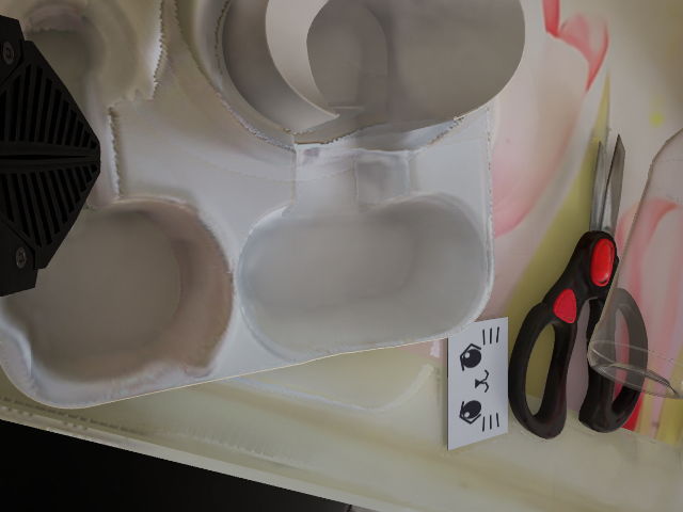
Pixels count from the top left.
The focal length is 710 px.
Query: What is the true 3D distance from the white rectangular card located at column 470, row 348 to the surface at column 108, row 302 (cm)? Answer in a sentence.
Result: The white rectangular card located at column 470, row 348 and the surface at column 108, row 302 sit about 19.7 centimetres from each other.
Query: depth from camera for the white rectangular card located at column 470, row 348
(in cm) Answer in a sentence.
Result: The white rectangular card located at column 470, row 348 lies at roughly 40.1 centimetres from the camera.
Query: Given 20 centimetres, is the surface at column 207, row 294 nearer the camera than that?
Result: No
